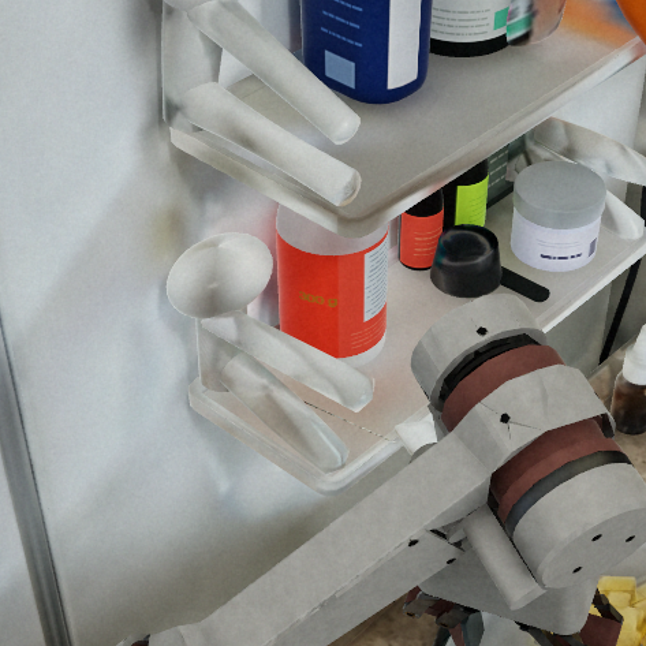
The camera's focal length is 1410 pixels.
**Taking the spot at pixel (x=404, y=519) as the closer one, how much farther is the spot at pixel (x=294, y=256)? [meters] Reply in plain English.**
Close to 0.285 m.

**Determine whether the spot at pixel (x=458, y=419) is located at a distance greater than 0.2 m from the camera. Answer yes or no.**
Yes

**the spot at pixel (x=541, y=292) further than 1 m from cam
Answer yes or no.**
No

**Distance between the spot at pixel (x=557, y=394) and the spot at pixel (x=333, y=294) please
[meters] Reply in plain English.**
It's about 0.312 m.

